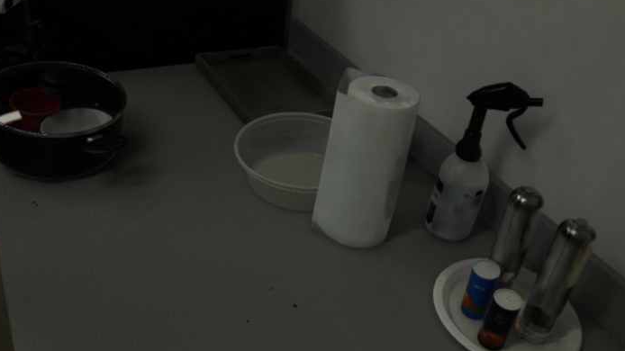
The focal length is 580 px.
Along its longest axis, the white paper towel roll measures 30 centimeters.
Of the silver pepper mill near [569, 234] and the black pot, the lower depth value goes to the silver pepper mill.
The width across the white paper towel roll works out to 13 centimeters.
